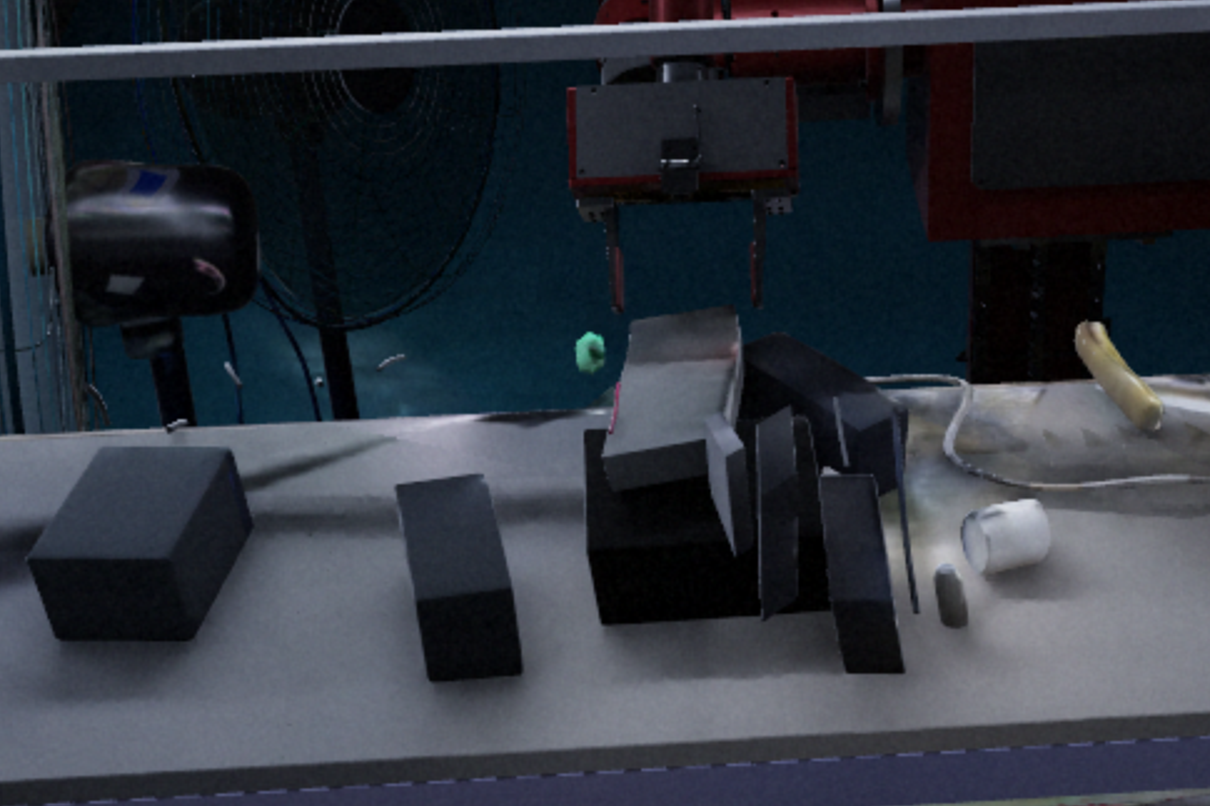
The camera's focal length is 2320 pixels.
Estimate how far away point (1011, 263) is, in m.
2.45
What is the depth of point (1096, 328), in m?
1.75
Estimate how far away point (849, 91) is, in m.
2.08
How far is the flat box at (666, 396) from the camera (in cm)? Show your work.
Real size ≈ 8.0 cm
Endpoints: (621, 386), (737, 412)
Size in the image = √((737 − 621)² + (412 − 386)²) = 119 px
Depth = focal length × real size ÷ size in the image = 2320 × 8.0 ÷ 119 = 156.0 cm
